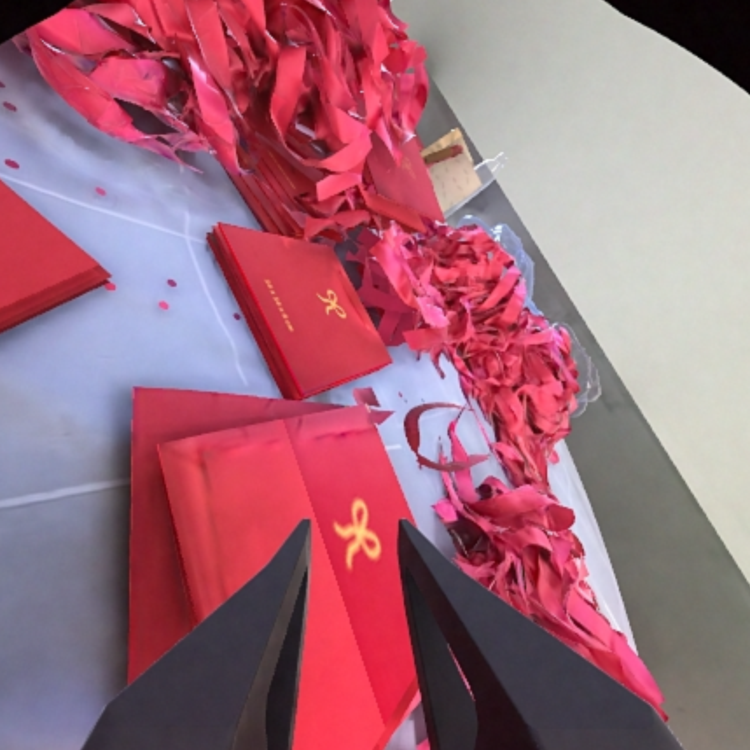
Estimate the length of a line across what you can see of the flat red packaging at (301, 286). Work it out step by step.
Physical size ≈ 14.0 cm
Endpoints: (276, 234), (347, 380)
Size in the image = √((347 − 276)² + (380 − 234)²) = 162 px
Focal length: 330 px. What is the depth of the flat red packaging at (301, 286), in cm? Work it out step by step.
Depth = focal length × physical size / size in the image = 330 × 14.0 / 162 = 28.5 cm
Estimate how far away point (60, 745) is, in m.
0.102
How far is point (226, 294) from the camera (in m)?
0.241
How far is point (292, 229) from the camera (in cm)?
31.7
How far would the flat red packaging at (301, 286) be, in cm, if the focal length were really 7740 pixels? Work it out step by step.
Depth = focal length × physical size / size in the image = 7740 × 14.0 / 162 = 668.9 cm
